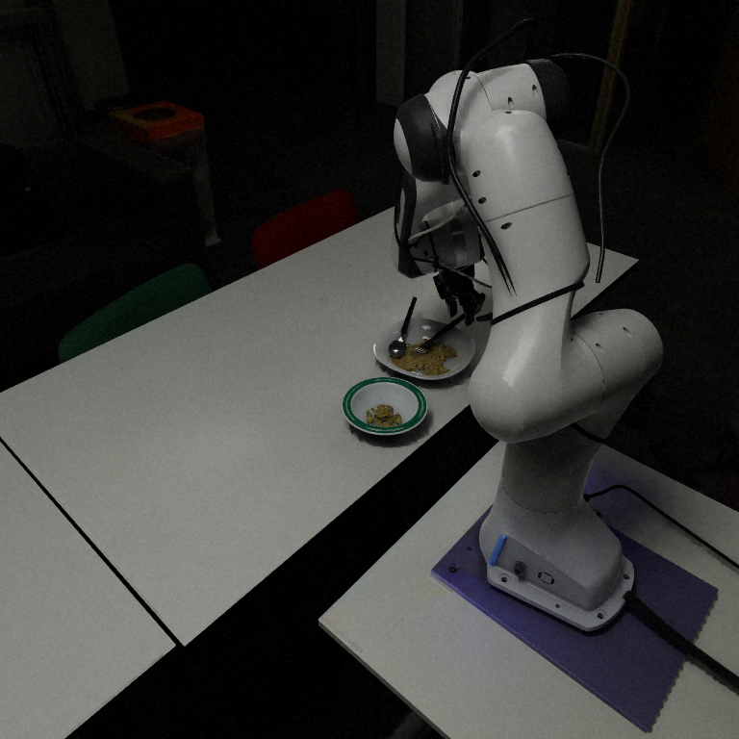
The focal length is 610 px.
Q: The spot at pixel 90,448 and the white bowl at 459,341: which is further from the camera?
A: white bowl at 459,341
Q: How much distance separates the camera from the spot at pixel 127,363, in cm? No need to be exact. Number only.
A: 136
Q: I want to know how far the spot at pixel 533,80 is from the camera. (Unit: cm) No need to be exact. Number only.
A: 71
Q: Is the spot at pixel 581,412 nearer than 40 centimeters to the camera or not? Write 1 for yes and 0 for no.
A: 0
Q: dist the white bowl at 459,341 to the spot at pixel 90,448, in cm? No need to be exact. Number only.
A: 79
Q: Which of the spot at pixel 88,726 and the spot at pixel 73,336 is at the greater distance from the camera?
A: spot at pixel 73,336
